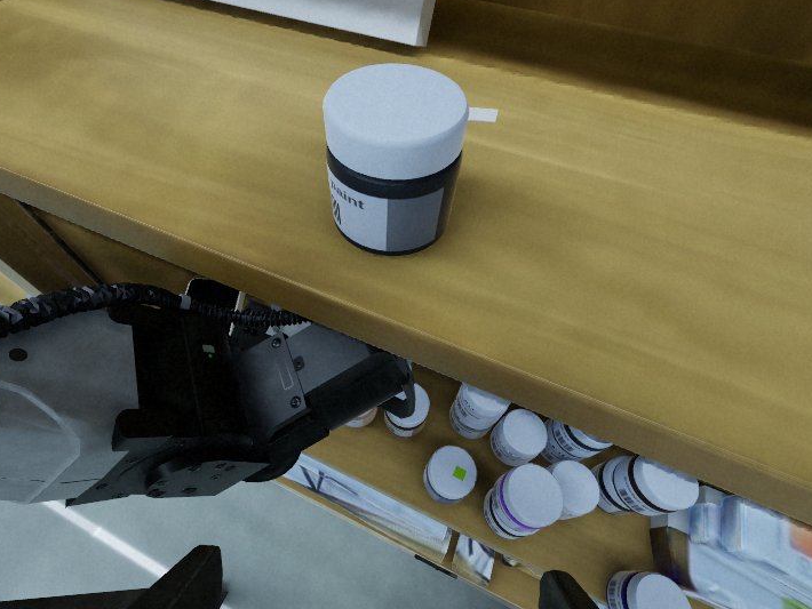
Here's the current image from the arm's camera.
Tell me the distance from the viewpoint to the paint jar at [500, 512]. I need it in centimeters. Approx. 35.0 centimetres.
Tell the distance of the fingers tips to the surface at [789, 581]. I need it in centimeters. Approx. 44.7 centimetres.
The paint jar at [500, 512] is to the right of the end effector, true? Yes.
How far is the surface at [88, 306] from the end of the gripper fingers? I need it in centimeters. Approx. 14.3 centimetres.
For alignment with the surface at [455, 418], is a left correction of the hand required? No.
What's the approach distance from the fingertips to the surface at [455, 418]? I need it in centimeters. Approx. 31.1 centimetres.
